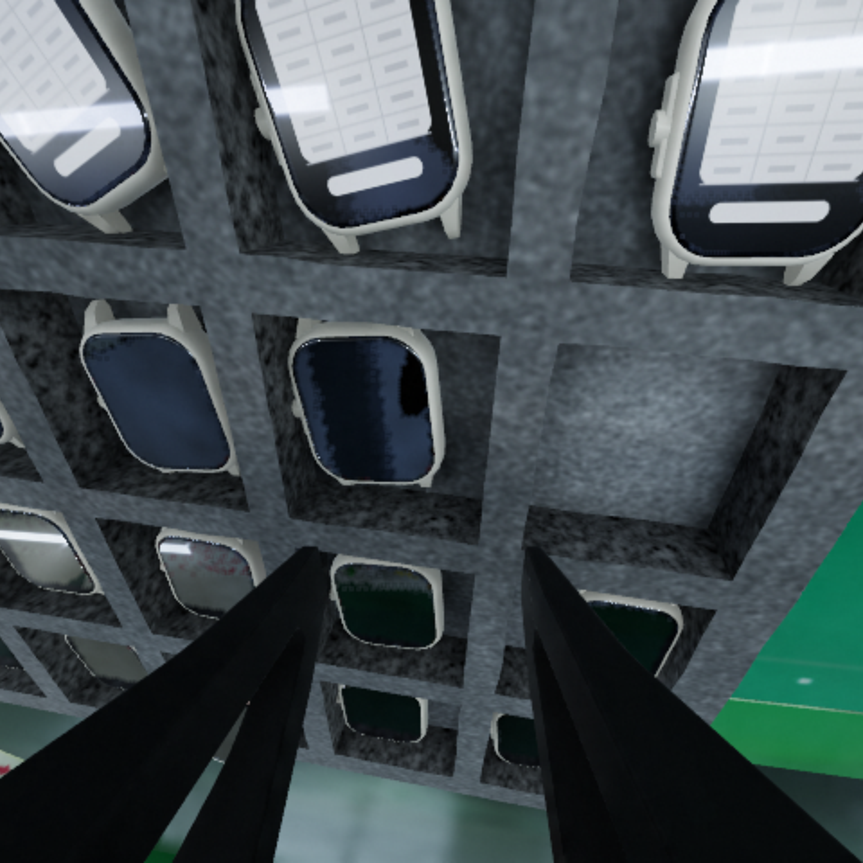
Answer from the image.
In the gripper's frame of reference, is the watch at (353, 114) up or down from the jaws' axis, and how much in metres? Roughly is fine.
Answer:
up: 0.08m
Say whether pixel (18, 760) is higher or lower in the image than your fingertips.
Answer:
lower
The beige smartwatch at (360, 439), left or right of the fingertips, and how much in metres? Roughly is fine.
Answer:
left: 0.02m
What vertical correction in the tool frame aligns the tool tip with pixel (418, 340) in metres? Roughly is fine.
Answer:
up: 0.04m
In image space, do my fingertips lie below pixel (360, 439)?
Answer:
yes
